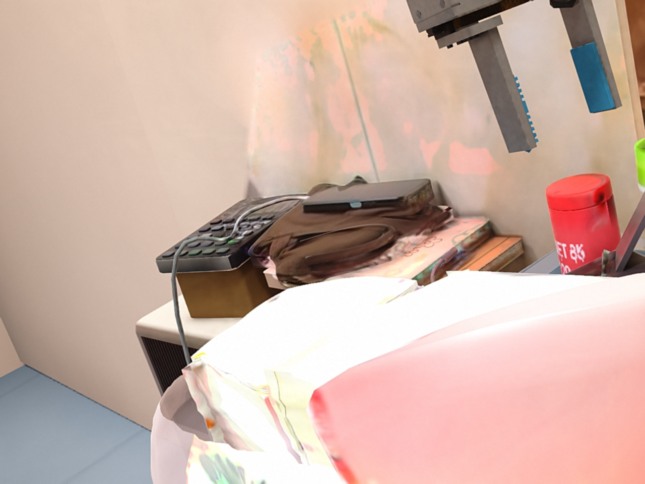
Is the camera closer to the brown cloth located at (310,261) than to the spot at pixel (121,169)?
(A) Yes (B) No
(A)
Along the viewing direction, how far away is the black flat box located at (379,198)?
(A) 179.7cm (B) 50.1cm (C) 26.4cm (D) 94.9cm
(D)
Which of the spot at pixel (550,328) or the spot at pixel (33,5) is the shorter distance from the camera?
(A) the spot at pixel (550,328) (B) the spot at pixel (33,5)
(A)
